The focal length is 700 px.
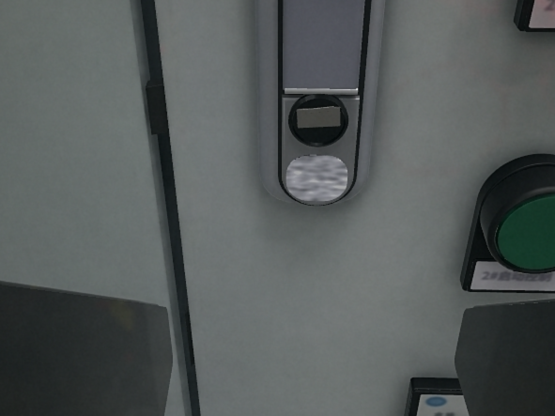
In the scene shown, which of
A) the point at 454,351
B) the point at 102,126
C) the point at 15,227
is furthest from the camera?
the point at 454,351

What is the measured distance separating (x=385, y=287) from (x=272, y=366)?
0.051m

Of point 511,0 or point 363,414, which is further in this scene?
point 363,414

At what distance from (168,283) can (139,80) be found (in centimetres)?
7.0

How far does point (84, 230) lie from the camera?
20.5cm

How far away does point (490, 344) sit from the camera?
0.093 meters

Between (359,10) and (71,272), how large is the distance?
11.9cm

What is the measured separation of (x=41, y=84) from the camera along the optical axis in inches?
6.99

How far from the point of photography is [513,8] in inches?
6.42

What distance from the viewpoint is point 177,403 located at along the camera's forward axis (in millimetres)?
252

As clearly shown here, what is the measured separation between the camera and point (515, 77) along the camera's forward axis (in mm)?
173

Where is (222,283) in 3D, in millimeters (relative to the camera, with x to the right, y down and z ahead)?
(-17, 23, 216)

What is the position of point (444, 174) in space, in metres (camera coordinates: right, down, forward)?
(0.045, -0.009, 0.190)

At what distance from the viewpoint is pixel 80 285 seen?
0.716ft

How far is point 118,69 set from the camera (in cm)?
17.4

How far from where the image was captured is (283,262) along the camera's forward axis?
211 millimetres

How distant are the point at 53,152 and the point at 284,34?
7.3 cm

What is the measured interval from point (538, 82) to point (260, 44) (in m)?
0.069

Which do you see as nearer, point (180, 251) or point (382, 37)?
point (382, 37)

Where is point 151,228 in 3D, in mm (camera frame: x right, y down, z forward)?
(-37, 6, 204)

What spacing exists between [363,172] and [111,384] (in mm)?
122

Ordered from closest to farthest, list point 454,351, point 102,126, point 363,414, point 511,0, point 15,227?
1. point 511,0
2. point 102,126
3. point 15,227
4. point 454,351
5. point 363,414

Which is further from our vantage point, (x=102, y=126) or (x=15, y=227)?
(x=15, y=227)
